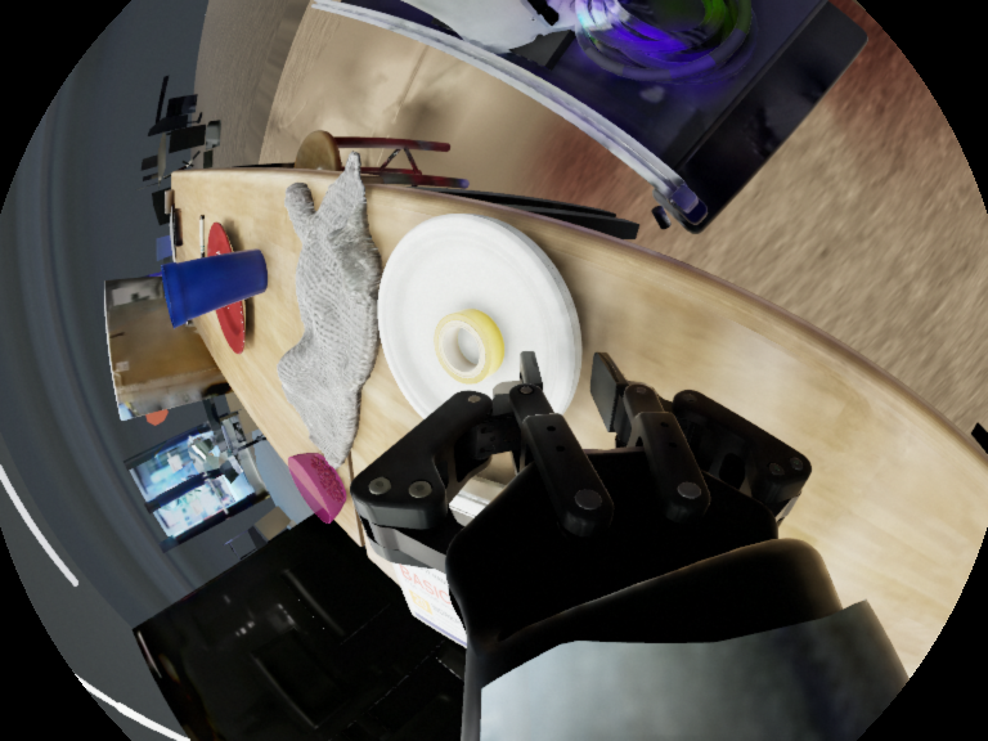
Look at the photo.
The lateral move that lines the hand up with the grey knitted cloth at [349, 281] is 145 millimeters left.
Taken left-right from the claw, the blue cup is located 383 millimeters left.
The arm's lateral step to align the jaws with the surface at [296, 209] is 227 millimeters left.
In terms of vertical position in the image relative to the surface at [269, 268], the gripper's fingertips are further down.
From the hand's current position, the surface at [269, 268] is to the left.
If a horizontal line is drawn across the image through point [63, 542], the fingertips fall above it.
